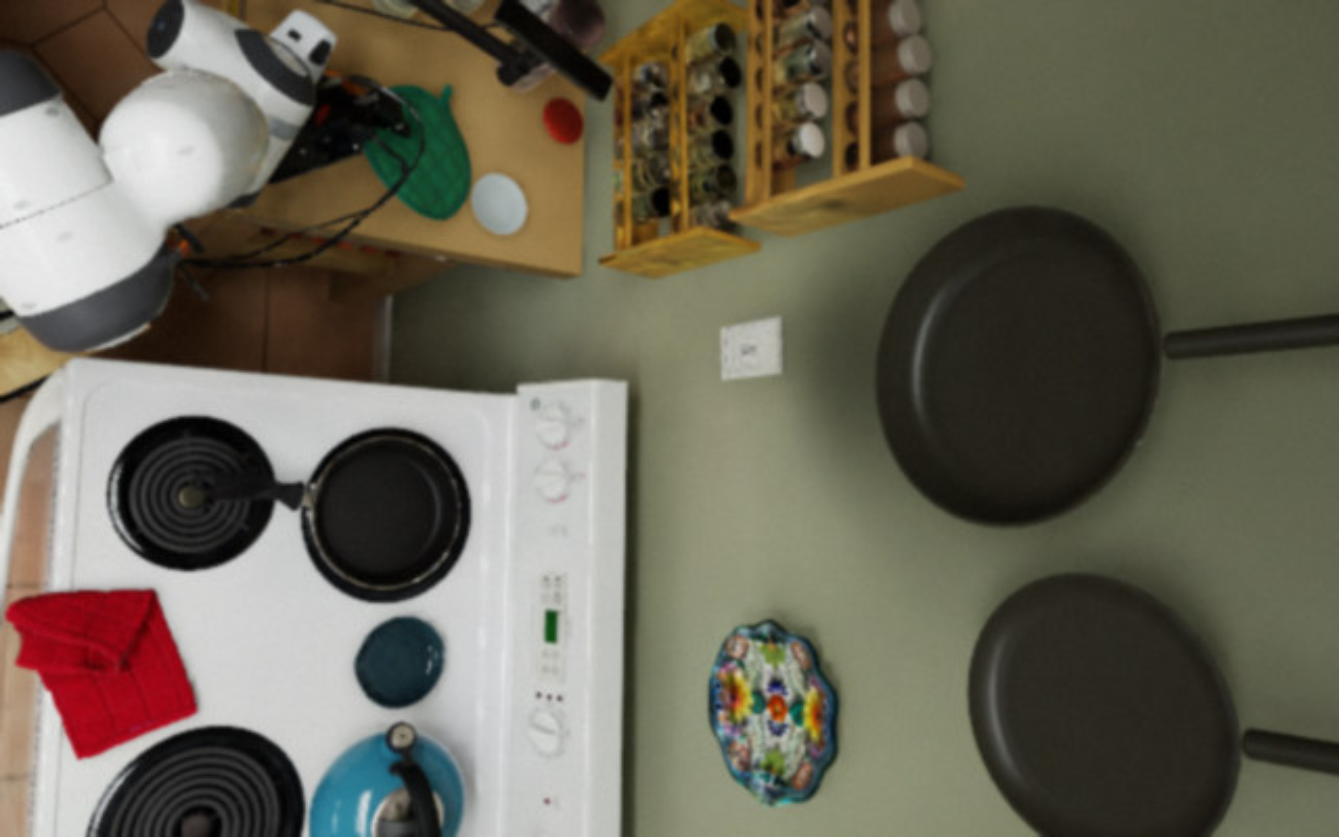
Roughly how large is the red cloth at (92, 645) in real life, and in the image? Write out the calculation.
Physical span ≈ 19.1 cm
Edge pixels: (72, 592), (129, 740)
Span in the image = √((129 - 72)² + (740 - 592)²) = 159 px
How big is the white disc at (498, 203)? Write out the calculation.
Physical span ≈ 9.2 cm
Edge pixels: (477, 182), (520, 225)
Span in the image = √((520 - 477)² + (225 - 182)²) = 61 px
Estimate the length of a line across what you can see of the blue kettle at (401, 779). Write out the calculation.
Physical span ≈ 18.2 cm
Edge pixels: (320, 779), (463, 779)
Span in the image = 463 - 320 = 143 px
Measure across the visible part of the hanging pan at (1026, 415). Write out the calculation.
Physical span ≈ 22.8 cm
Edge pixels: (1004, 209), (1144, 432)
Span in the image = √((1144 - 1004)² + (432 - 209)²) = 263 px
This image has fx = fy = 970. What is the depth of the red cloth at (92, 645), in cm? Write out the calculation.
Depth = focal length · physical span / span in the image = 970 · 19.1 / 159 = 116.5 cm
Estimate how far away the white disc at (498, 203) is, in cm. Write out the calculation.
Depth = focal length · physical span / span in the image = 970 · 9.2 / 61 = 146.3 cm
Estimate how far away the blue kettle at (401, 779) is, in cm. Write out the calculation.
Depth = focal length · physical span / span in the image = 970 · 18.2 / 143 = 123.5 cm
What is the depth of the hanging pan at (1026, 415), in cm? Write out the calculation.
Depth = focal length · physical span / span in the image = 970 · 22.8 / 263 = 84.1 cm
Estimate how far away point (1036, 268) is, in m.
0.87
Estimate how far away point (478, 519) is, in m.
1.45
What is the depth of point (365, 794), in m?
1.21
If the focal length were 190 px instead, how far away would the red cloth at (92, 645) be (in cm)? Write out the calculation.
Depth = focal length · physical span / span in the image = 190 · 19.1 / 159 = 22.8 cm
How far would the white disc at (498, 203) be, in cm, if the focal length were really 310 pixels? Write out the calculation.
Depth = focal length · physical span / span in the image = 310 · 9.2 / 61 = 46.8 cm
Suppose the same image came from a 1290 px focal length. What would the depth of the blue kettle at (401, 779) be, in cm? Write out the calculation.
Depth = focal length · physical span / span in the image = 1290 · 18.2 / 143 = 164.2 cm
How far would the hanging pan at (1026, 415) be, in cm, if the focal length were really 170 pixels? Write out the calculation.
Depth = focal length · physical span / span in the image = 170 · 22.8 / 263 = 14.7 cm
